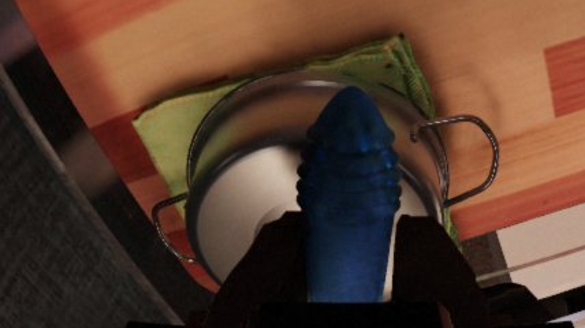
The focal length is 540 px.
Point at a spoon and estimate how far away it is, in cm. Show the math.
Pixel: (360, 187)
Edges: (297, 194), (401, 194)
Size in the image = 401 - 297 = 104 px
Actual size ≈ 2.5 cm
Depth = focal length * actual size / size in the image = 540 * 2.5 / 104 = 13.0 cm
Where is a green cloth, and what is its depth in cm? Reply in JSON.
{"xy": [163, 120], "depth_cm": 18.2}
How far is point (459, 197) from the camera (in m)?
0.192
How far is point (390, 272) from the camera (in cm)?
17.9
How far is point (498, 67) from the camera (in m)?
0.183
